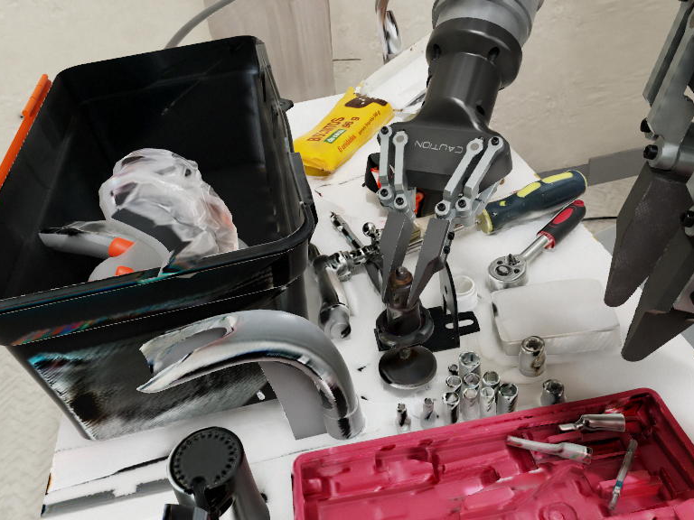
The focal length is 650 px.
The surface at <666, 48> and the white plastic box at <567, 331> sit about 275 mm from each other.
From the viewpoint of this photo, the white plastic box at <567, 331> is 462 mm away.
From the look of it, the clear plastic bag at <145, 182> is 367 mm from the camera.
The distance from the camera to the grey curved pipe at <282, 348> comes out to 370 mm.
